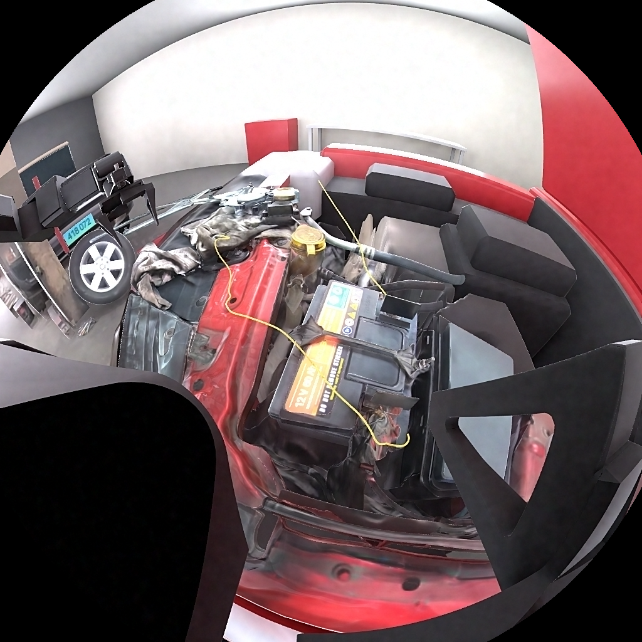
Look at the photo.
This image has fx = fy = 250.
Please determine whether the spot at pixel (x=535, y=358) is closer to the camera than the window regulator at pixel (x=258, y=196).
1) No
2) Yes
1
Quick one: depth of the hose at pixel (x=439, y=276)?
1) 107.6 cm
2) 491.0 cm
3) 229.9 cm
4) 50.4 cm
4
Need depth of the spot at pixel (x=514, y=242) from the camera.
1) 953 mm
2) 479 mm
2
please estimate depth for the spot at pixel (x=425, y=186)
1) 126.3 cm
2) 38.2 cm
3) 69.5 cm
3
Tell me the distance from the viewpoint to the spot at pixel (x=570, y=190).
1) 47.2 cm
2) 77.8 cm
1
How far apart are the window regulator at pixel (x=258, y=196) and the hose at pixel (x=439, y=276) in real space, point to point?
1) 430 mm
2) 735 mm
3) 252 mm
1
